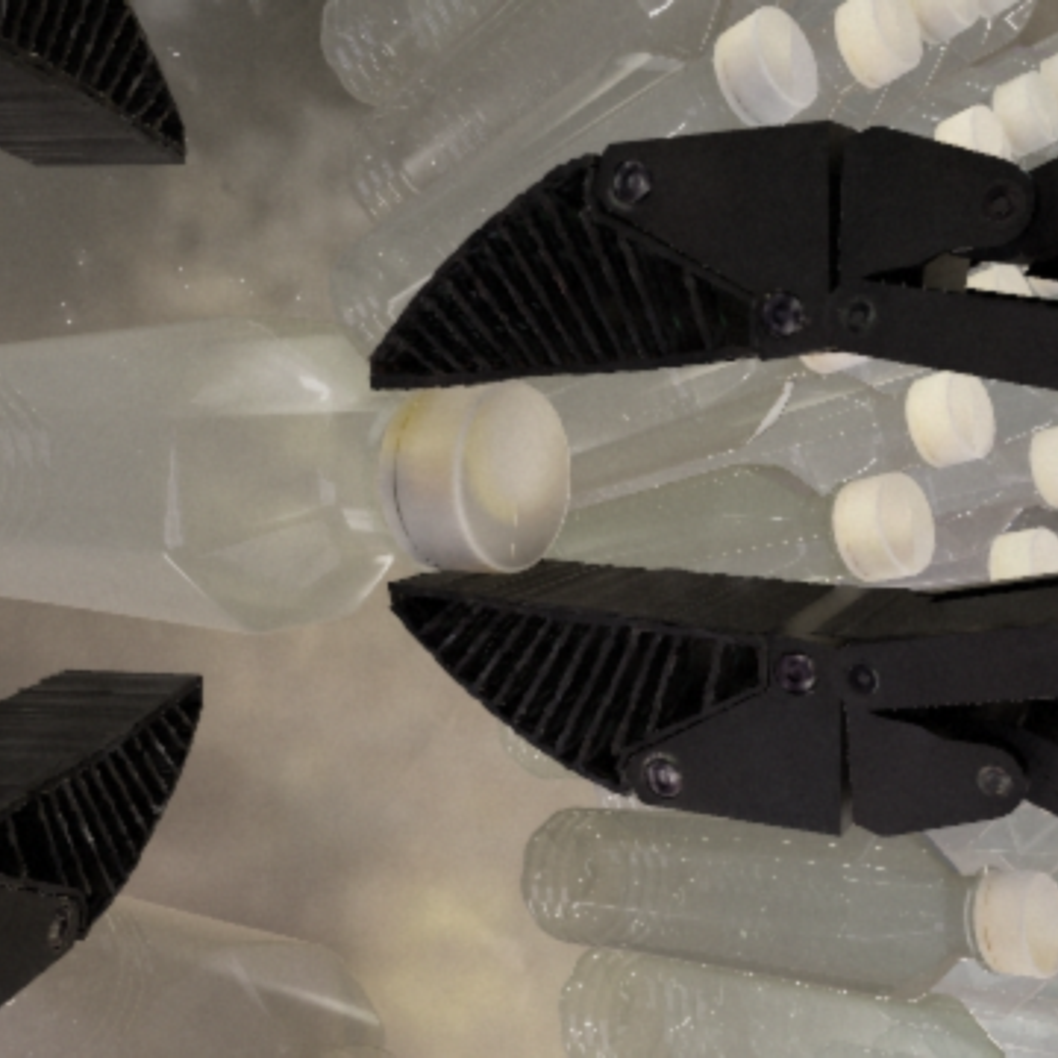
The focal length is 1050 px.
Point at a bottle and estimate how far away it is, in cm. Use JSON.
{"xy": [168, 445], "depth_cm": 16.2}
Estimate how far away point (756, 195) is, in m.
0.116
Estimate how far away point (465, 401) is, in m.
0.150
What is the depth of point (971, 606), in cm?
12.9
